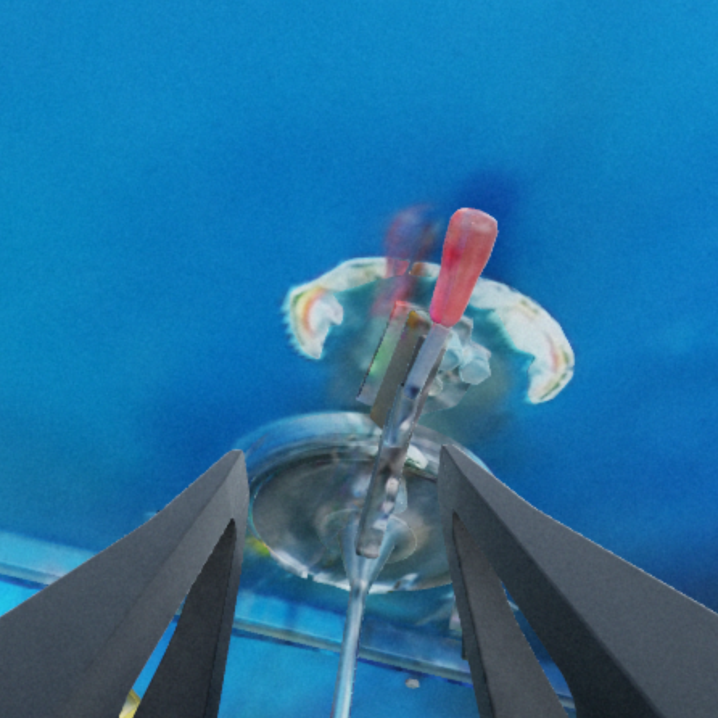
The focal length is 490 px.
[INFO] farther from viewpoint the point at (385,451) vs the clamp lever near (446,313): The point at (385,451)
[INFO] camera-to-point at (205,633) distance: 89mm
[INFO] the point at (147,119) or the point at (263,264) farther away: The point at (263,264)
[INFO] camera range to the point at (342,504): 243mm
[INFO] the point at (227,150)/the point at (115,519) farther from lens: The point at (115,519)
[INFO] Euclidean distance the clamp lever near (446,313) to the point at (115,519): 277mm
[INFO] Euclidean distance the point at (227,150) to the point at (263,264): 42mm
